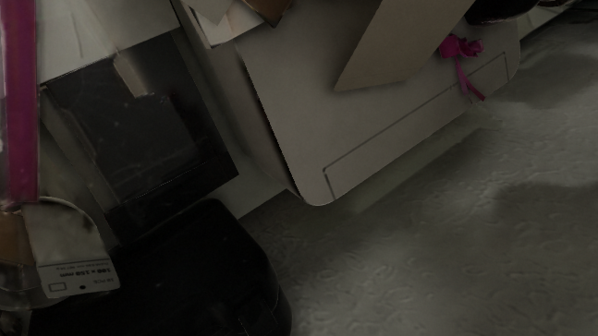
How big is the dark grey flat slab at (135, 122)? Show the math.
Actual span ≈ 19.3 cm
Endpoints: (104, 57), (179, 211)
Span in the image = √((179 − 104)² + (211 − 57)²) = 171 px
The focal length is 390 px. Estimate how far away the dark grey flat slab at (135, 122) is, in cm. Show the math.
Distance from the camera = focal length × actual span ÷ span in the image = 390 × 19.3 ÷ 171 = 44.0 cm
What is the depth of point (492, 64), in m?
0.515
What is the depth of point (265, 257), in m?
0.387
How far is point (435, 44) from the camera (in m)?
0.392
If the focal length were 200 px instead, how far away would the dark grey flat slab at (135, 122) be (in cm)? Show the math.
Distance from the camera = focal length × actual span ÷ span in the image = 200 × 19.3 ÷ 171 = 22.6 cm
